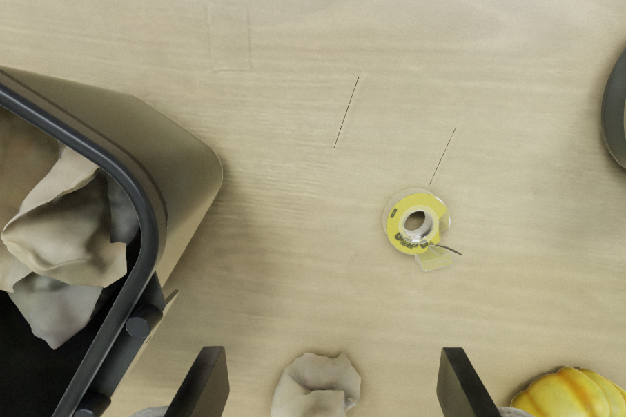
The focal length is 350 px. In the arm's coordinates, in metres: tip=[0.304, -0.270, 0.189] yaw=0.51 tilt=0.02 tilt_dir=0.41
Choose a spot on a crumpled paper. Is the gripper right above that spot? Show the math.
Crumpled paper: at (319, 410)
Going straight down, the gripper lands at: (328, 219)
Offset right in the picture ~ -0.010 m
Offset up in the picture ~ -0.171 m
Picture right, in the arm's axes = (cos(yaw), sin(yaw)) = (cos(0.51), sin(0.51)) = (0.873, 0.488)
Picture up, in the arm's axes = (-sin(yaw), cos(yaw)) = (-0.488, 0.873)
Move = offset right * picture right + offset up * picture up = -0.010 * (0.873, 0.488) + (-0.171) * (-0.488, 0.873) = (0.075, -0.154) m
Target = tip + move = (0.304, -0.270) + (0.075, -0.154) = (0.379, -0.424) m
Length of the move = sqrt(0.075**2 + (-0.154)**2) = 0.171 m
Lined up (within 0.02 m)? 0.171 >= 0.02, so no
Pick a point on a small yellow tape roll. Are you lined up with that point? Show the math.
Small yellow tape roll: at (391, 216)
Going straight down, the gripper lands at: (328, 219)
Offset right in the picture ~ 0.051 m
Offset up in the picture ~ 0.008 m
Picture right, in the arm's axes = (cos(yaw), sin(yaw)) = (cos(0.51), sin(0.51)) = (0.873, 0.488)
Picture up, in the arm's axes = (-sin(yaw), cos(yaw)) = (-0.488, 0.873)
Move = offset right * picture right + offset up * picture up = 0.051 * (0.873, 0.488) + 0.008 * (-0.488, 0.873) = (0.041, 0.032) m
Target = tip + move = (0.304, -0.270) + (0.041, 0.032) = (0.345, -0.238) m
Length of the move = sqrt(0.041**2 + 0.032**2) = 0.052 m
Lined up (within 0.02 m)? 0.052 >= 0.02, so no
